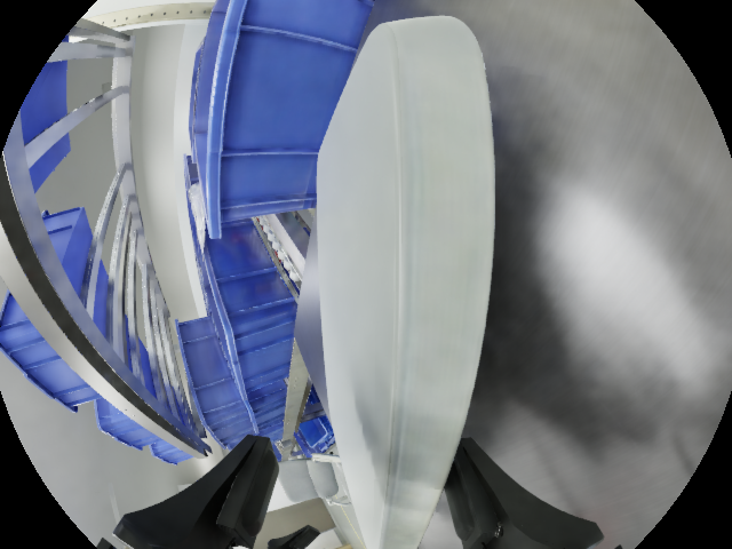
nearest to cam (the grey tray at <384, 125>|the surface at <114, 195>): the grey tray at <384, 125>
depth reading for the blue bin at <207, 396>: 72 cm
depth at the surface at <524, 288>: 12 cm
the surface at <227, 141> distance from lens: 23 cm
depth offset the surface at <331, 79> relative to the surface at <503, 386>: 11 cm
